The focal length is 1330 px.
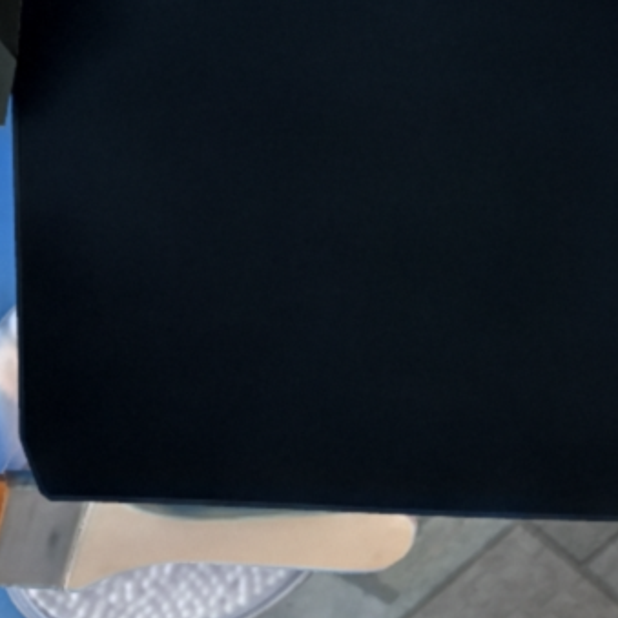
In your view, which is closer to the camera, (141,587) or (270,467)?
(270,467)

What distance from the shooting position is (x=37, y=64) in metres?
0.122

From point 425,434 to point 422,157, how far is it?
26 millimetres

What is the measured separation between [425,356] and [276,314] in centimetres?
1.4

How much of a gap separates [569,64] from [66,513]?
0.224m

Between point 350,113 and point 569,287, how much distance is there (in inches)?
1.01

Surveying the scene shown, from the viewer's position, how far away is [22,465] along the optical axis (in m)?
0.316

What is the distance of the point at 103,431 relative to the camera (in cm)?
12.4

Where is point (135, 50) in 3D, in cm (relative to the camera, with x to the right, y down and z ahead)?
(-1.6, -2.4, 12.2)

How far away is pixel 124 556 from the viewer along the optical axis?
1.087ft

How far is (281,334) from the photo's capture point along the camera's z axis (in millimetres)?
123

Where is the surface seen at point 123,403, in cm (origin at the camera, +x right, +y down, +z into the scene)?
(-1.7, 0.9, 12.4)

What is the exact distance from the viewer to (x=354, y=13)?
121mm

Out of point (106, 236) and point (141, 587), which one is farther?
point (141, 587)

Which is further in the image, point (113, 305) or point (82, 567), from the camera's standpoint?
point (82, 567)

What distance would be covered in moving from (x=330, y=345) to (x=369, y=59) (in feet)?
0.087

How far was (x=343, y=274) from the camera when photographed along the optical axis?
12.2 cm

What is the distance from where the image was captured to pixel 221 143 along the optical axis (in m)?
0.122

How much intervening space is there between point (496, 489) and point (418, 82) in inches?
1.50

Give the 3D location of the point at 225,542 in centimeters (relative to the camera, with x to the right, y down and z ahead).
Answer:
(-2.1, 5.9, 33.9)

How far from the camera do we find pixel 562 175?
4.79 inches
